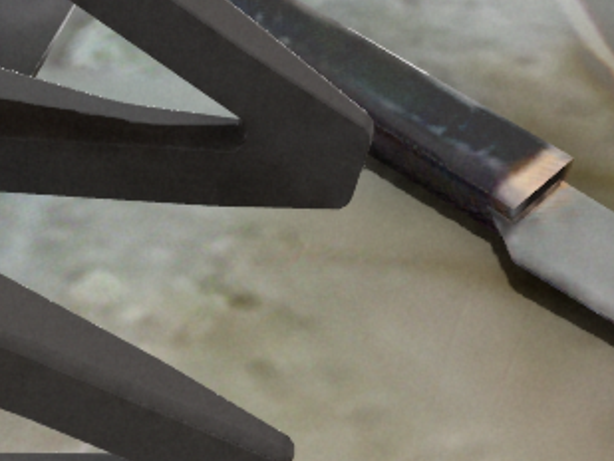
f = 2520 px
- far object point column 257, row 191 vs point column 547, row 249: point column 547, row 249
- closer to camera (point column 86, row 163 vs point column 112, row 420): point column 112, row 420
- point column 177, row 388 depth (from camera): 26.5 centimetres
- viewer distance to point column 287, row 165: 31.2 centimetres
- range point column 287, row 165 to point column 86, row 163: 2.7 centimetres
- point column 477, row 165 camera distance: 57.7 centimetres
